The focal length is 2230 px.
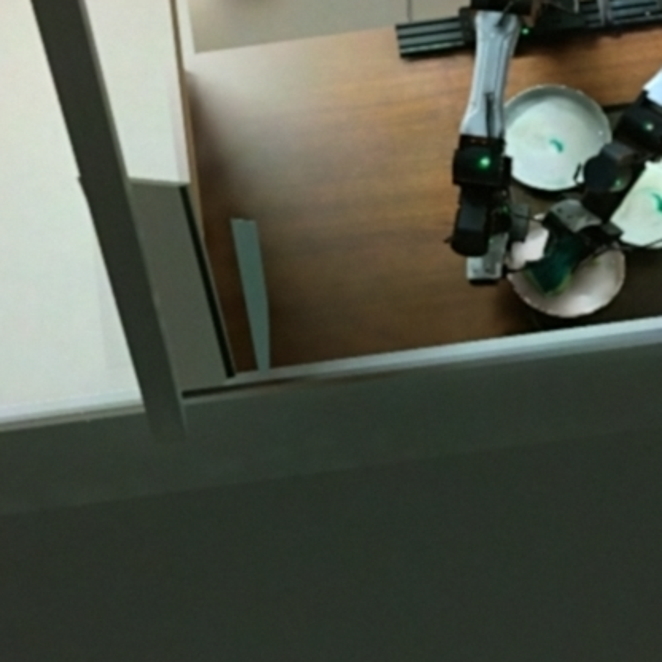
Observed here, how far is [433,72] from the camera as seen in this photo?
12.036 ft

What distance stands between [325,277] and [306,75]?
1.267 ft

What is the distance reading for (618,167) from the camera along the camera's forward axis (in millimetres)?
3287

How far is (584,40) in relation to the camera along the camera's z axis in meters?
3.683

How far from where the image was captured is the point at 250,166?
3.599 m

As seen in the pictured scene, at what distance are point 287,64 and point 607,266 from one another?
64.4 cm

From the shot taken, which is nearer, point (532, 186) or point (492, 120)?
point (492, 120)

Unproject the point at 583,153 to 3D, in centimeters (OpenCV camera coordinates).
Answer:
(40.0, -28.1, 356.3)

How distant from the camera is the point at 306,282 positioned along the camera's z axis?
3487 millimetres

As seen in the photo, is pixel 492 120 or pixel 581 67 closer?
pixel 492 120

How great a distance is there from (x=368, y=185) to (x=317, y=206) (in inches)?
3.49

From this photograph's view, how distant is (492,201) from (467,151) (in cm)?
8.4

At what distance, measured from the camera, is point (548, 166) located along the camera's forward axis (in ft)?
11.669

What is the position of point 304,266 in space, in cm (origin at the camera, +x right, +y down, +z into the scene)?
(-4.1, -10.1, 350.2)

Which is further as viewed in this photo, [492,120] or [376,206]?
[376,206]

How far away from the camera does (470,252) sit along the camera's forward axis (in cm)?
328.3

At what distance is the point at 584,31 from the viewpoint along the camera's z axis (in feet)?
12.101
